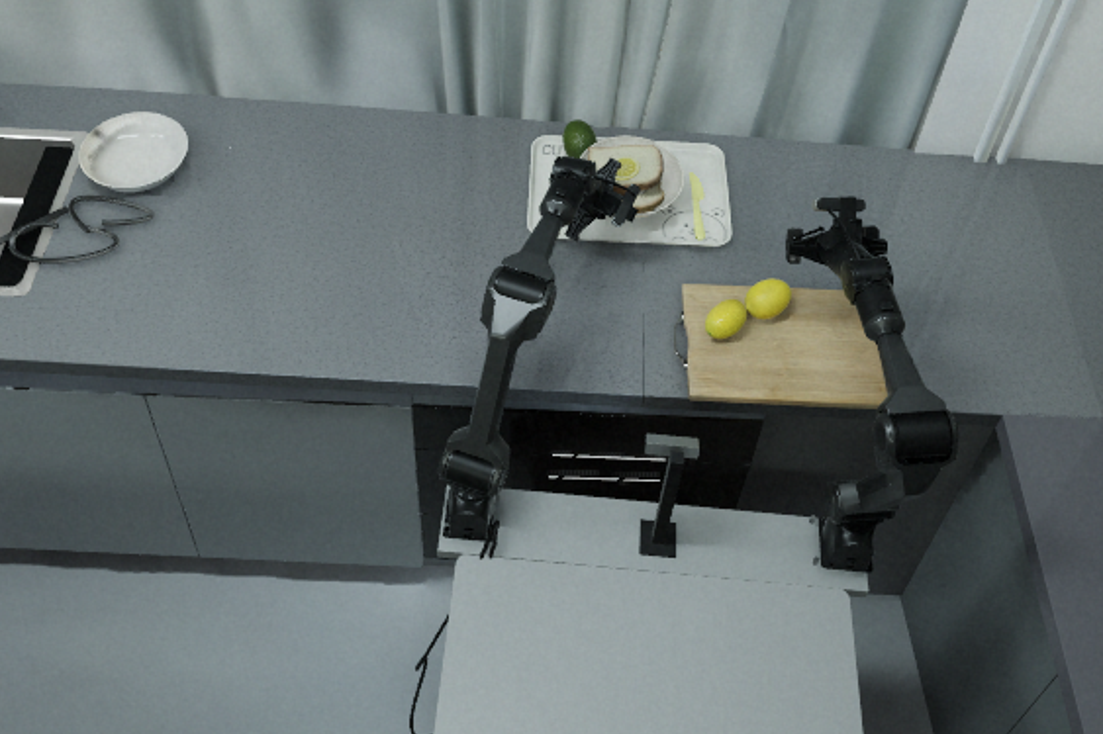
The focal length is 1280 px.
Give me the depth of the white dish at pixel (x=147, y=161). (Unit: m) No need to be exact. 2.4 m.
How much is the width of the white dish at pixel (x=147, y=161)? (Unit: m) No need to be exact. 0.2 m.
